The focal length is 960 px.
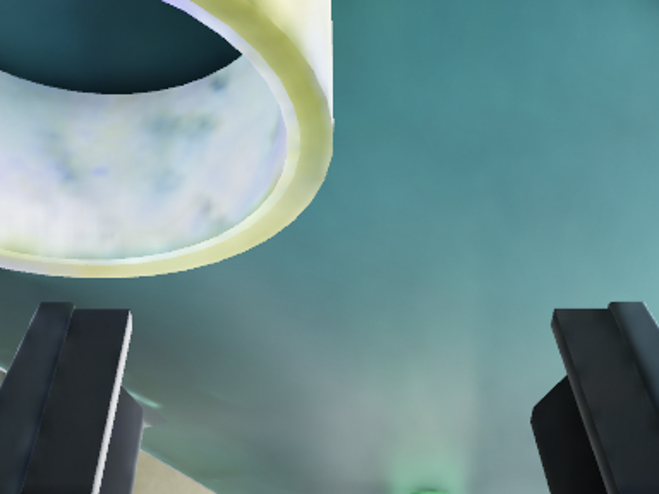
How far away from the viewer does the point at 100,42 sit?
0.624ft

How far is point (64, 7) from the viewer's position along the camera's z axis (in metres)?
0.182

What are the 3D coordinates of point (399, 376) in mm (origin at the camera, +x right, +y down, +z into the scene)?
(24, 46, 339)

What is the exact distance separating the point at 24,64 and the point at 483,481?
31.9cm

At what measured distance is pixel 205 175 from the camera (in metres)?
0.185

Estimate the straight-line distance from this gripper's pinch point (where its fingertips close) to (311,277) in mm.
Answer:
138

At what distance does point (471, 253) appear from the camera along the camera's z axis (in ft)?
0.868

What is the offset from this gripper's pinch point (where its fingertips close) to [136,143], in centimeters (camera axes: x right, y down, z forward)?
(-4.1, -3.5, 5.8)

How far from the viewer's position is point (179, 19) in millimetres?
185

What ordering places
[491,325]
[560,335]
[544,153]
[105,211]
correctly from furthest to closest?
1. [491,325]
2. [544,153]
3. [105,211]
4. [560,335]

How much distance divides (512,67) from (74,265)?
9.7cm

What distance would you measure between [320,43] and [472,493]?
0.358m

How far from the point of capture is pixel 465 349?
31.9 cm

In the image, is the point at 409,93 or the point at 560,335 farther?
the point at 409,93

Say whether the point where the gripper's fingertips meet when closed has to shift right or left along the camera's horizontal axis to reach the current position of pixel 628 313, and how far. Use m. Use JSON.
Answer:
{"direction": "right", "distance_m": 0.038}

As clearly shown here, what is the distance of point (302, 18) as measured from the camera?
138 millimetres

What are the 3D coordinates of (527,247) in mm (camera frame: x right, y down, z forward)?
(54, 0, 263)

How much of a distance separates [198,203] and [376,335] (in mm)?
138

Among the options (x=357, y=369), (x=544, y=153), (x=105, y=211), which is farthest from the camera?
(x=357, y=369)

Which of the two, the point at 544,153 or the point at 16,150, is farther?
the point at 544,153

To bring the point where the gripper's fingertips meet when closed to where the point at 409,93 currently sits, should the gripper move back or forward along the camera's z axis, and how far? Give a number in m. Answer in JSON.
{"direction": "forward", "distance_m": 0.068}

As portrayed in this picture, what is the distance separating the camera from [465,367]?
333 mm

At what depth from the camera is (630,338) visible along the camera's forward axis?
123mm

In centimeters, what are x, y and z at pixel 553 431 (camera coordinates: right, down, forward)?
(3.1, 2.5, 13.3)

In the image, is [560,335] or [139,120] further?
[139,120]

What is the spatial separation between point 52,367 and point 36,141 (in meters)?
0.089

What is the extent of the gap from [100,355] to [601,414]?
2.39 inches
